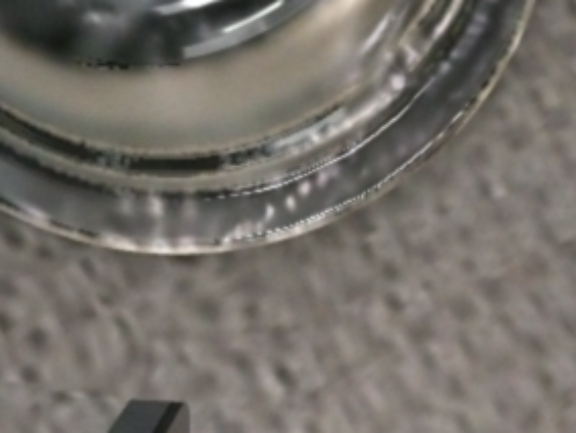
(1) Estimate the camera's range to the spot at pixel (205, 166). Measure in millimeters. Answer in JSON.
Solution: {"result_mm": 210}
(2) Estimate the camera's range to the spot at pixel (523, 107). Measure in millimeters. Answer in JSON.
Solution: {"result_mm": 217}
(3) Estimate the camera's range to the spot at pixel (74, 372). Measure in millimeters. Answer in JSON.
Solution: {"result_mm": 221}
